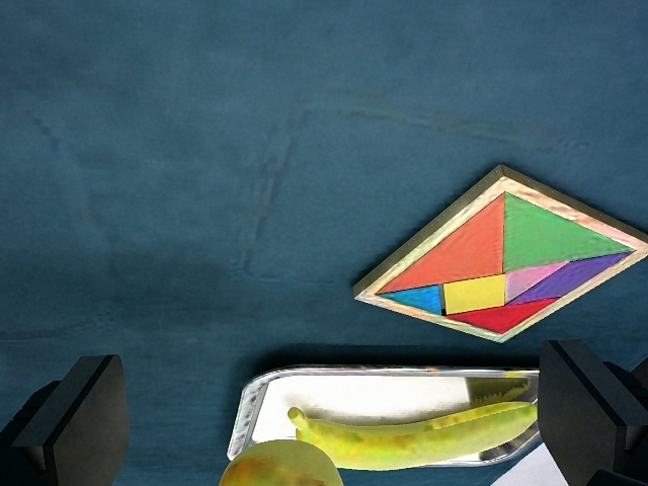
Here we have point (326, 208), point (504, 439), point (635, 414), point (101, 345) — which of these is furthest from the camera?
point (504, 439)

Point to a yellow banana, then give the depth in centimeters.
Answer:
[403,454], 54.6 centimeters

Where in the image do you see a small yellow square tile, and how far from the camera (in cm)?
(478, 292), 40.5 cm

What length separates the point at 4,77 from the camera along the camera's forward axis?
10.60 inches

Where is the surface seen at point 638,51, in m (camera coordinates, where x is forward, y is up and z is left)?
(0.282, 0.077, -0.126)

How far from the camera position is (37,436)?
0.109 meters

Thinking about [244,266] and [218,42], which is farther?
[244,266]

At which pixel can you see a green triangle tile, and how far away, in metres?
[536, 238], 0.366 metres

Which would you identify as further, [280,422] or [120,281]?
[280,422]

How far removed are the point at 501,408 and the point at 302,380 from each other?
16.0 cm

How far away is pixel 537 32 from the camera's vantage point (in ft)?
0.888

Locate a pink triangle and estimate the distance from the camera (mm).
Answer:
(516, 281), 399 mm

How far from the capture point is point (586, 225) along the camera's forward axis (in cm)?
36.0

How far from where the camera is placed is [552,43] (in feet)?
0.903

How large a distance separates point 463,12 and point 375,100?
5.1cm

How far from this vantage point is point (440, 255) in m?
0.372

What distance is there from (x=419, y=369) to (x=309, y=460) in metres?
0.132

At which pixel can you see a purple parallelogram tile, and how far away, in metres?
(547, 289), 0.407 metres

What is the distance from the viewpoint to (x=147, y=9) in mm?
250

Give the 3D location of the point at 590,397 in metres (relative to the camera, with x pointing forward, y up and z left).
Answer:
(0.116, -0.026, -0.044)

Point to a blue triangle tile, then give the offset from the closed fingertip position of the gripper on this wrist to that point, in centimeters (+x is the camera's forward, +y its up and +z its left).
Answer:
(428, 299), offset (25.6, -0.4, -5.9)

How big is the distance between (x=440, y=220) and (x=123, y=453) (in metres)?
0.241

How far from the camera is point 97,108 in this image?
28.5cm
